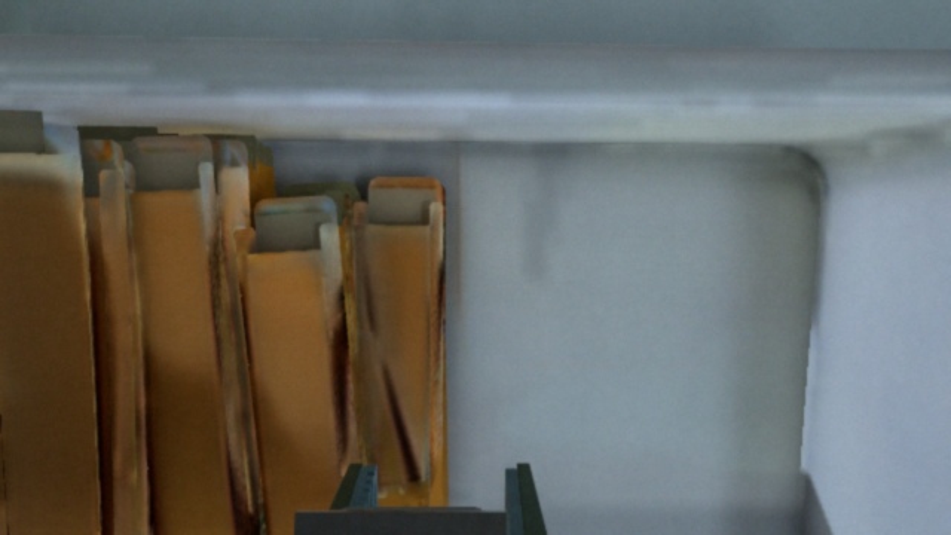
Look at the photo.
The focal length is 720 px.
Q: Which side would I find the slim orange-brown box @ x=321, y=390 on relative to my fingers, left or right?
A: left
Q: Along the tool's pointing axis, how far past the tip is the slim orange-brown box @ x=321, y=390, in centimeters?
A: 3.8
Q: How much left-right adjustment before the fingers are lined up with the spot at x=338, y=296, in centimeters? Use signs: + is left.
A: 3.4
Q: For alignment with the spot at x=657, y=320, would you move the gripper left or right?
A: right
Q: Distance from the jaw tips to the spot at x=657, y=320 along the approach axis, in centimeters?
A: 8.2
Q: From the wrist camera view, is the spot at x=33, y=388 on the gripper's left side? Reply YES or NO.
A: YES
